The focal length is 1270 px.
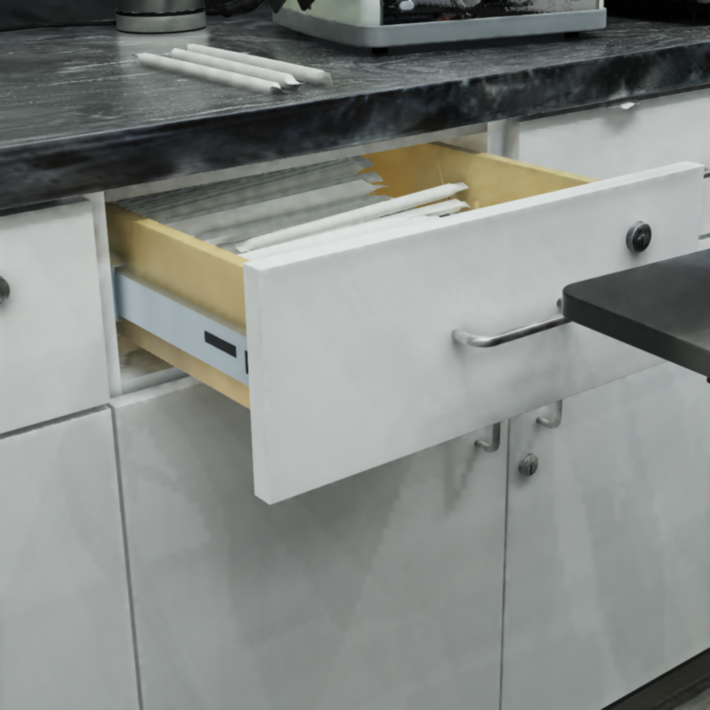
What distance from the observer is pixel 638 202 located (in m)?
0.936

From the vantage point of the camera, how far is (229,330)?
0.829 metres

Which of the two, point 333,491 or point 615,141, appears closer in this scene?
point 333,491

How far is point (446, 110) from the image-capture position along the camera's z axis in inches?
41.76

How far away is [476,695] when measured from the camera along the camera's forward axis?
4.354 ft

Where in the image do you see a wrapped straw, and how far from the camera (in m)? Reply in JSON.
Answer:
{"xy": [271, 85], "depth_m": 1.000}

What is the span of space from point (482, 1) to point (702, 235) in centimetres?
35.1

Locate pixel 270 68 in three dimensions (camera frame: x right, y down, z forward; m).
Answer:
(-0.072, -0.246, 1.088)

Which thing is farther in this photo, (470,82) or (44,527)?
(470,82)

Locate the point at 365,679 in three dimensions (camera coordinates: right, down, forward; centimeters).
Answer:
(1.0, 31.2, 121.4)

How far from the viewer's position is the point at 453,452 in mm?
1198

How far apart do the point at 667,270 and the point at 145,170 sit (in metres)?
0.369

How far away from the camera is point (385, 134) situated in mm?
1028

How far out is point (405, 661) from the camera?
124.2 centimetres

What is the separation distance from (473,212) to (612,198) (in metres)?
0.126

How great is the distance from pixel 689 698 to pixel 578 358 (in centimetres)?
89.3

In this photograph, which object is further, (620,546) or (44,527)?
(620,546)

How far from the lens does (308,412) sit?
0.797 metres
